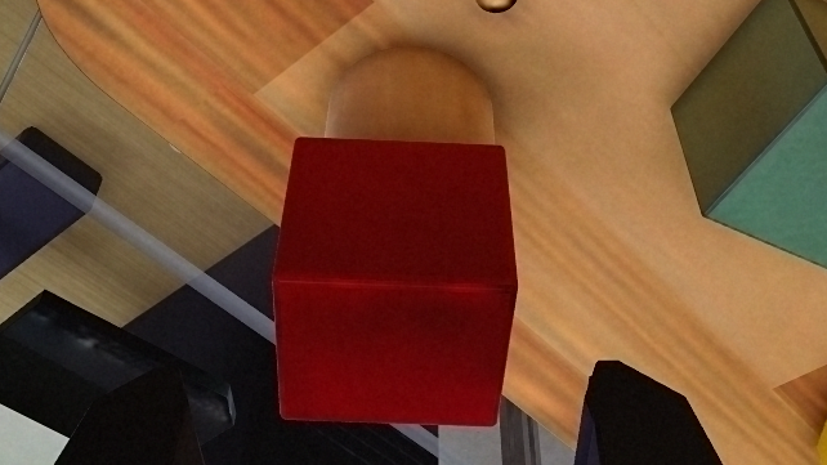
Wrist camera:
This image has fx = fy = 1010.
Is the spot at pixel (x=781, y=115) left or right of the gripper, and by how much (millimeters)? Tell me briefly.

56 millimeters right, more or less.

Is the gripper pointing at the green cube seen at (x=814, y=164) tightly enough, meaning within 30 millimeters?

No

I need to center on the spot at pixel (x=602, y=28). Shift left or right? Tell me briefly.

Pretty sure it's right.

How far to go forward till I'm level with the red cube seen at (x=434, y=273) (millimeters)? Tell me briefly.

Roughly 11 millimeters ahead of the tips.

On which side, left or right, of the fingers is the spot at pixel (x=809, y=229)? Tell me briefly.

Right for the spot at pixel (x=809, y=229).

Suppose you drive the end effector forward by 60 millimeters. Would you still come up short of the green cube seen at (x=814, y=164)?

No

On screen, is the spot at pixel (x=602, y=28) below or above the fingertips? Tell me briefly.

The spot at pixel (x=602, y=28) appears above the fingertips in the picture.

